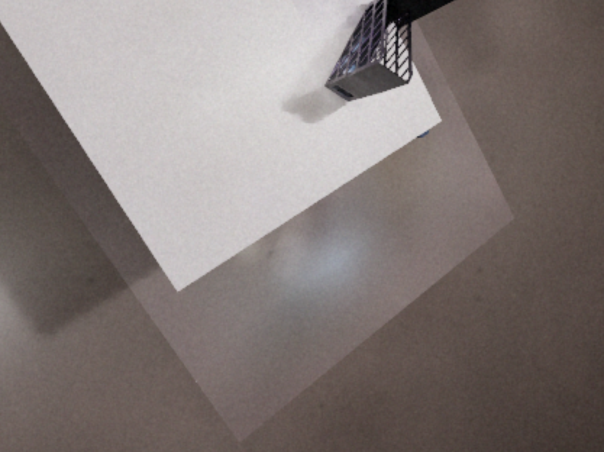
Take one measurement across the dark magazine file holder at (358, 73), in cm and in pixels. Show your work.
Physical size ≈ 25.6 cm
Edge pixels: (358, 98), (407, 7)
Size in the image = √((407 - 358)² + (98 - 7)²) = 103 px
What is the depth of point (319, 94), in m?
1.24
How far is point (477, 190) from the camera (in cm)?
233.3
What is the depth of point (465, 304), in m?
2.31
